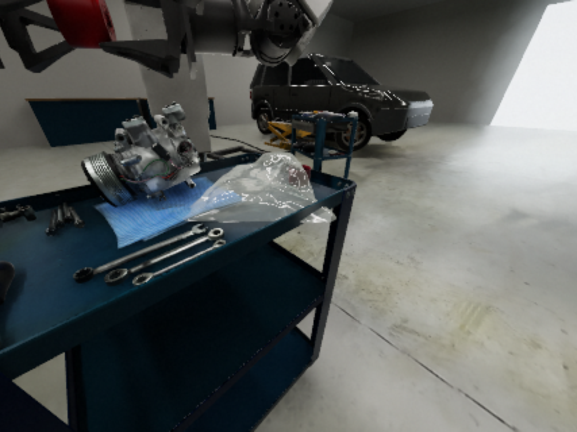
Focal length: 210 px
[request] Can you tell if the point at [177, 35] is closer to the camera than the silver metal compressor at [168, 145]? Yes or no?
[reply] Yes
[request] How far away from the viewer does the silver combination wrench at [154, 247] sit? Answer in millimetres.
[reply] About 293 mm
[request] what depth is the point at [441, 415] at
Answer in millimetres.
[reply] About 794 mm
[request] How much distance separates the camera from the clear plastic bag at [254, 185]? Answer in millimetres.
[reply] About 473 mm
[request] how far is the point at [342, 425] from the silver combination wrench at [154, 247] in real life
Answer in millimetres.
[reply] About 882 mm
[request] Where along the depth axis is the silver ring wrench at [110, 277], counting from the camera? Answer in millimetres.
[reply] About 239 mm
